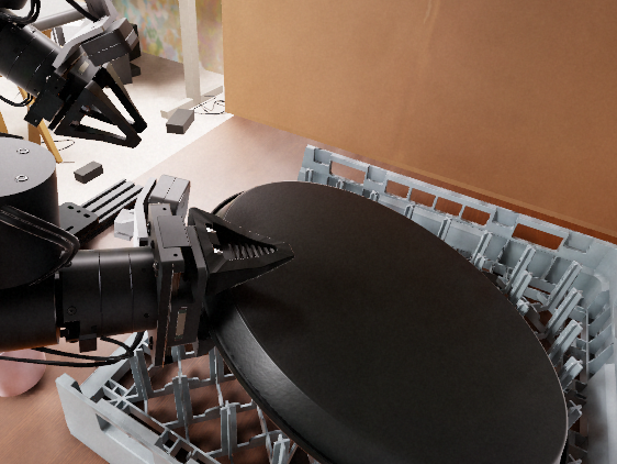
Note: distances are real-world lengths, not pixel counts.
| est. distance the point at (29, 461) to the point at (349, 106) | 72.2 cm. |
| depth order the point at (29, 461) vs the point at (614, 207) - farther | The point at (614, 207). |
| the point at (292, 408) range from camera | 27.5 cm. |
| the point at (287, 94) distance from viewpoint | 89.2 cm. |
